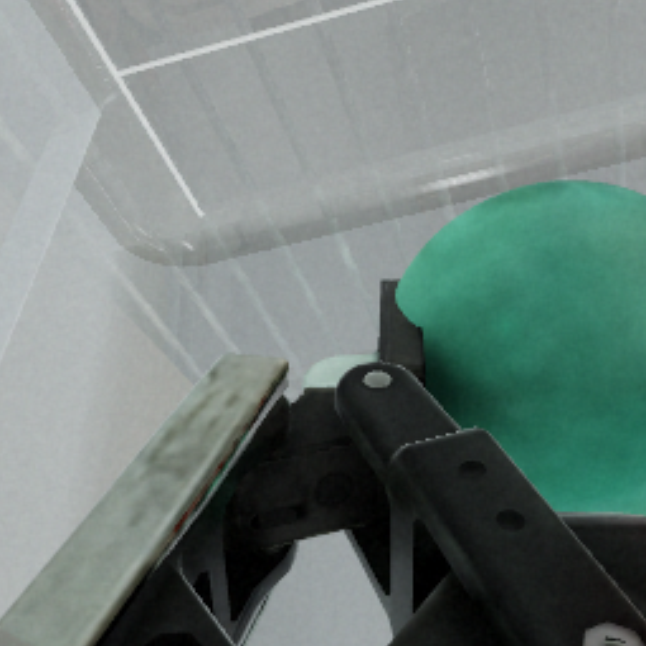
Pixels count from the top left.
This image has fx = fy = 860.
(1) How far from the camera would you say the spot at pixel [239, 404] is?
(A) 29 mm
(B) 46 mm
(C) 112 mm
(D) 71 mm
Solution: (C) 112 mm
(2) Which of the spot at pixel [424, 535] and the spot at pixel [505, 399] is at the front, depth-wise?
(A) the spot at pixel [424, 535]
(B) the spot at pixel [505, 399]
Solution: (A) the spot at pixel [424, 535]
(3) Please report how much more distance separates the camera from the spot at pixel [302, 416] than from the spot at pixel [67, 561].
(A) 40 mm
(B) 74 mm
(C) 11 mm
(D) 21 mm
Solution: (A) 40 mm
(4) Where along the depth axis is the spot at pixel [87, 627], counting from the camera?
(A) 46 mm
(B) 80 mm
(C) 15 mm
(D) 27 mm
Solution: (B) 80 mm
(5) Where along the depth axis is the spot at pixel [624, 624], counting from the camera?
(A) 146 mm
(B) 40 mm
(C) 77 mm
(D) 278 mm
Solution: (C) 77 mm
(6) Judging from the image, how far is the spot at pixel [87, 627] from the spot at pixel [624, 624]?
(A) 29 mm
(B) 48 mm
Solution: (B) 48 mm
